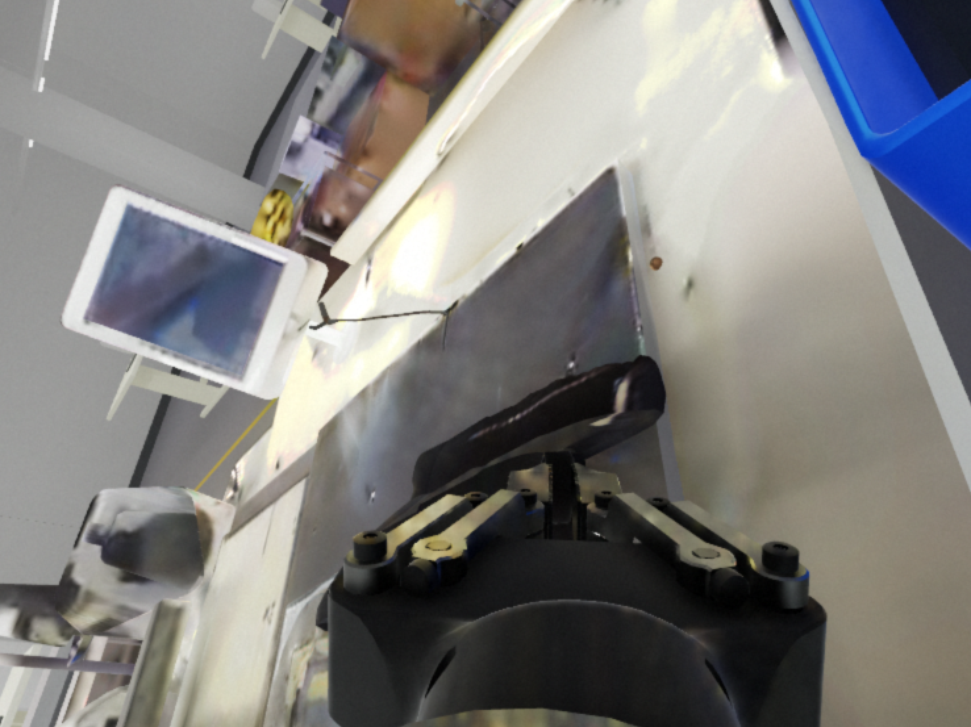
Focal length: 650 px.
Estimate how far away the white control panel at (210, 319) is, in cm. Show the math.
Physical span: about 15.2 cm
Edge pixels: (190, 372), (245, 232)
Span in pixels = sqrt((245 - 190)^2 + (372 - 232)^2) = 150 px
Depth = focal length * physical span / span in pixels = 650 * 15.2 / 150 = 65.9 cm
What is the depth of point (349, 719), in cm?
11.6
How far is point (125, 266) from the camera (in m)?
0.654
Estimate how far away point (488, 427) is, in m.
0.396
